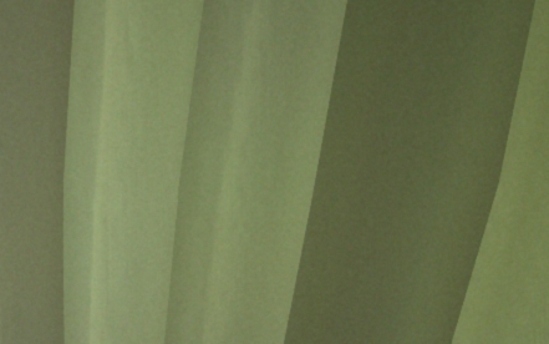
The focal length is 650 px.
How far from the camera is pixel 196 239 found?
2.3 cm

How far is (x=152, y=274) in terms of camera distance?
2.4 cm

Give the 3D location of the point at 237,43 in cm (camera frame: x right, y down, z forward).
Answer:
(-0.1, -0.4, 2.0)

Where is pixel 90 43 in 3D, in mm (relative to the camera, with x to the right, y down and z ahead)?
(-6, -4, 21)

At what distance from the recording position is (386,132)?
0.028m

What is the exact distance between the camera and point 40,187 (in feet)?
0.074

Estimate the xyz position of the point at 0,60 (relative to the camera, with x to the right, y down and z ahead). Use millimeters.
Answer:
(-9, -4, 20)

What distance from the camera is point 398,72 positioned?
0.088 feet

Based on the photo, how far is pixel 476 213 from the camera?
1.22 inches

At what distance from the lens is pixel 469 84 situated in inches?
1.10

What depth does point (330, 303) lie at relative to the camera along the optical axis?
30 millimetres

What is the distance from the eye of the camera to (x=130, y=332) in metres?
0.024
